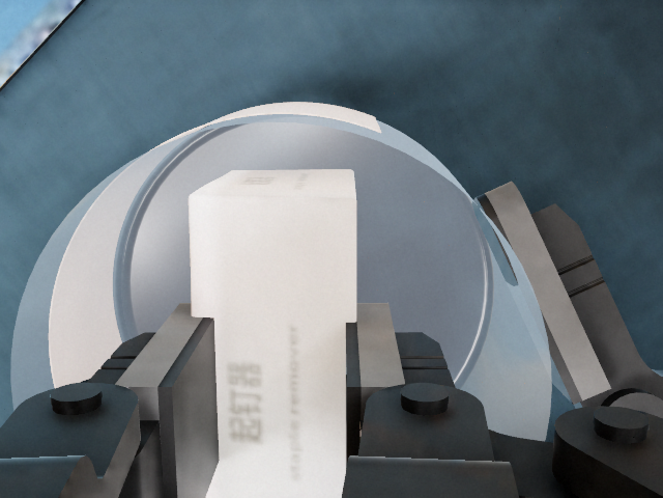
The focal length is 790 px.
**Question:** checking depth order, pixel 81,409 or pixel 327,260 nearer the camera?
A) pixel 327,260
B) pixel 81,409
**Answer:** B

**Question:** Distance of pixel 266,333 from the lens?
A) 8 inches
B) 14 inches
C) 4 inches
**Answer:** C

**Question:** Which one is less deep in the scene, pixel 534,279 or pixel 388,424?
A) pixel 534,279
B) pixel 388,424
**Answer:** B

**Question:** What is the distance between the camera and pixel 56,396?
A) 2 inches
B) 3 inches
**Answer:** B

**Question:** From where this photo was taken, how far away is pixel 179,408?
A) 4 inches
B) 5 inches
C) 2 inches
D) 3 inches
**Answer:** A

